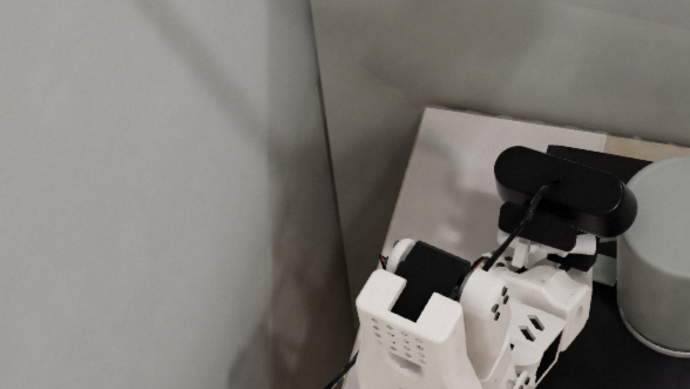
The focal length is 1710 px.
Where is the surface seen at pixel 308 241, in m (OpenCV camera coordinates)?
(-0.028, 0.036, 1.298)

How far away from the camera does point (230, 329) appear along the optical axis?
113.0 centimetres

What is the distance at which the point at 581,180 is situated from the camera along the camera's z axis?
1.00 metres

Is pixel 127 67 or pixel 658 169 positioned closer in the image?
pixel 127 67

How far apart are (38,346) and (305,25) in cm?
43.2

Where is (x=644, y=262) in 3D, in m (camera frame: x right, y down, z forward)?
(0.179, 0.041, 1.020)

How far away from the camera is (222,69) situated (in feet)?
3.32

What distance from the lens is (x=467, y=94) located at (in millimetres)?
1202

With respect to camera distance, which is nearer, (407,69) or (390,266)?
(390,266)

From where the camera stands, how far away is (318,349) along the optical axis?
4.596ft

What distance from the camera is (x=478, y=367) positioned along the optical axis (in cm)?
90.7

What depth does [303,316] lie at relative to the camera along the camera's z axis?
1.33 m

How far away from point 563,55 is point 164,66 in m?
0.34

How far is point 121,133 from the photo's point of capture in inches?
34.08

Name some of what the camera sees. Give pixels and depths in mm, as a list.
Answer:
- light grey cup (685, 269): 1012 mm

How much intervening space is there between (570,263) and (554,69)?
6.61 inches

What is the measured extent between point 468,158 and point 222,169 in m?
0.22

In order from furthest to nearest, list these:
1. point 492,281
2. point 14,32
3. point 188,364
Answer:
1. point 188,364
2. point 492,281
3. point 14,32
